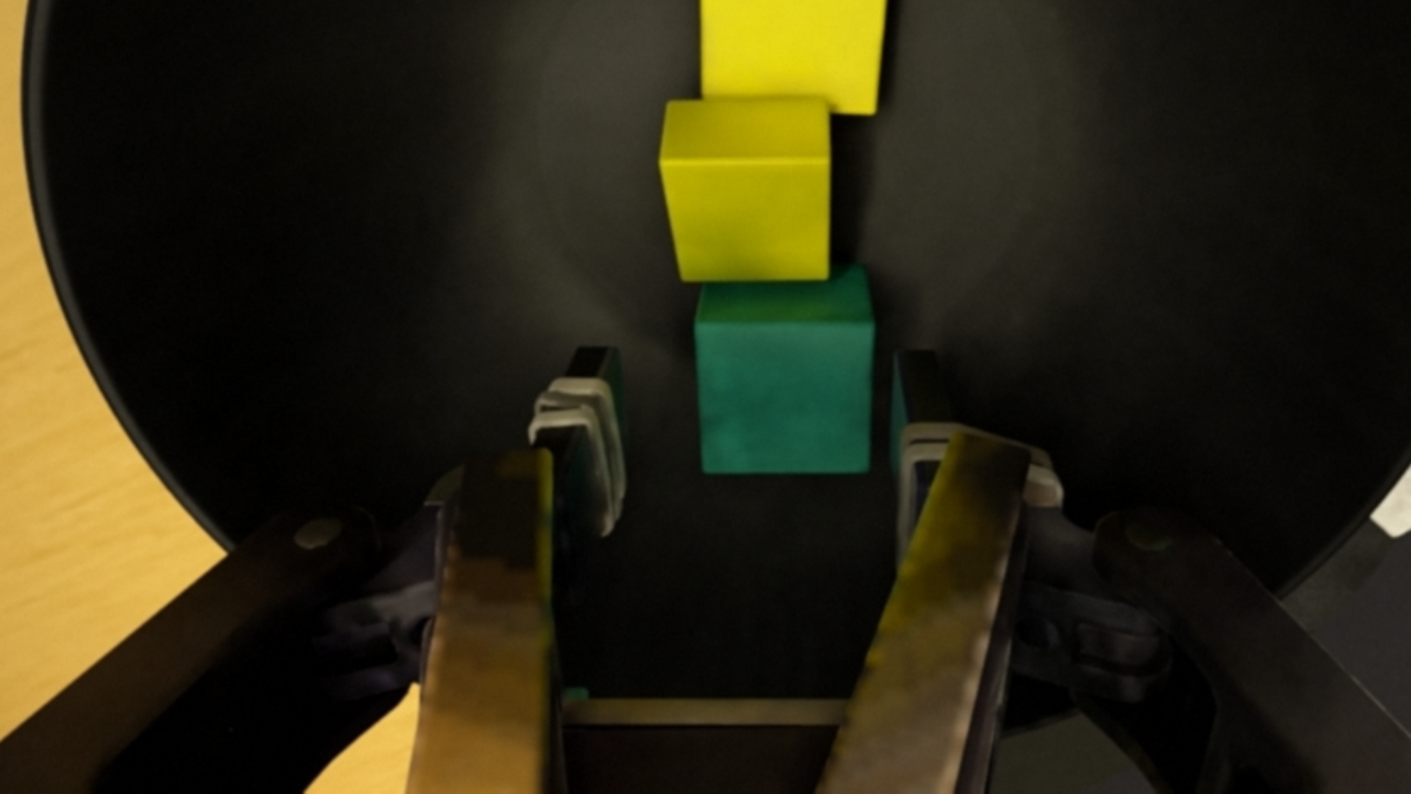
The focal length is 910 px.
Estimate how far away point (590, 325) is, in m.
0.184
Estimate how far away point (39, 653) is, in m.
0.242
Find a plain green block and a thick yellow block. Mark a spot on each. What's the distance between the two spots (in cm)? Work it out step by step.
Plain green block: pixel (798, 411), depth ≈ 16.2 cm
Thick yellow block: pixel (748, 221), depth ≈ 15.1 cm
Gap in the image plane ≈ 3.4 cm
Depth gap = 16.2 − 15.1 = 1.1 cm
Distance = √(gap in the image plane² + depth gap²) = √(3.4² + 1.1²) = 3.6 cm
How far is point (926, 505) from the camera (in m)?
0.100
